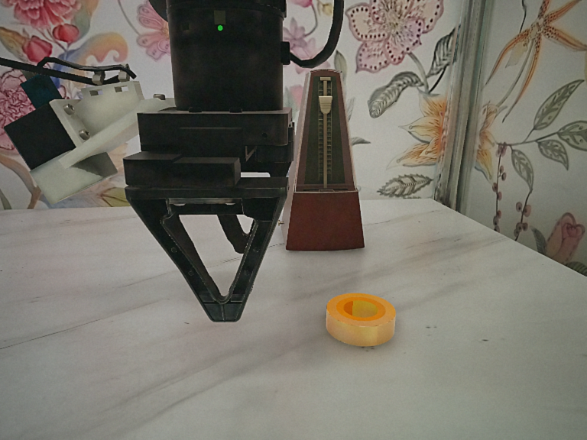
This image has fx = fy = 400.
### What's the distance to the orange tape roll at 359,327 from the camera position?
275 mm

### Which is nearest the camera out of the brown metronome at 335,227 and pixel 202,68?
pixel 202,68

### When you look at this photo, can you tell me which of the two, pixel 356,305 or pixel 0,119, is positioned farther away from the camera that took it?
pixel 0,119

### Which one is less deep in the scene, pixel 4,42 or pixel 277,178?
pixel 277,178

